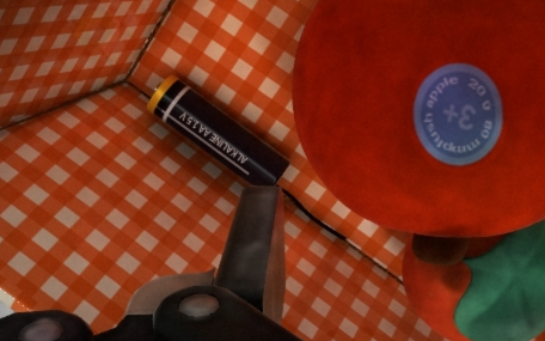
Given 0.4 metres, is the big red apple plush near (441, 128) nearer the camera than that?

Yes.

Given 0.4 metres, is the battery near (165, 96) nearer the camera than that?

Yes.

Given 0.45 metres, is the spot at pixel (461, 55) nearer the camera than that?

Yes.

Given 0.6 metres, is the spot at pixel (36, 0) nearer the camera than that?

Yes.

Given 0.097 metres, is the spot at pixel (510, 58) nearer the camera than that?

No.

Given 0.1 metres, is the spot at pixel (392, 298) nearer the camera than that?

No.

